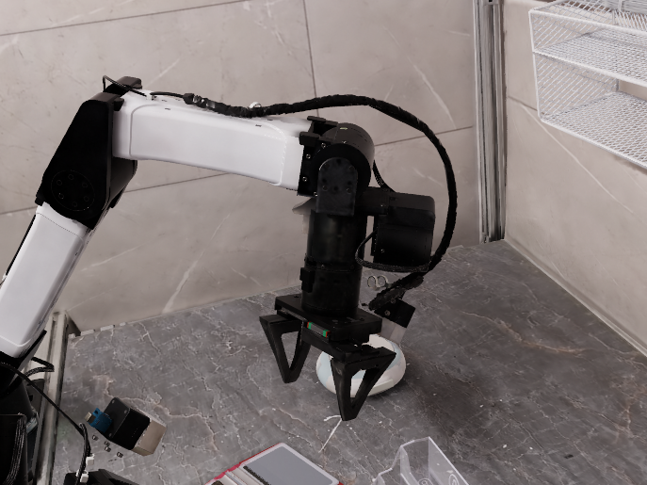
**Question:** Distance from the red card holder at x=318, y=483 to the white wire basket at x=538, y=52? Give it in cm.
**Answer:** 51.6 cm

**Question:** From where this photo was taken, how far away is the white wire basket at x=538, y=52? Give it in cm.
**Answer:** 84.8 cm

**Question:** From the camera's point of view, which is nearer: the red card holder at x=318, y=483 or pixel x=250, y=397?
**Answer:** the red card holder at x=318, y=483

**Question:** Which is the closer of the two, pixel x=197, y=440 or pixel x=140, y=344?
**Answer:** pixel x=197, y=440

**Question:** What distance is pixel x=352, y=51 from the camera at? Give it in cm.
**Answer:** 119.2 cm

**Question:** Need depth of pixel x=223, y=78 from the camera. Give it in cm.
**Answer:** 116.2 cm

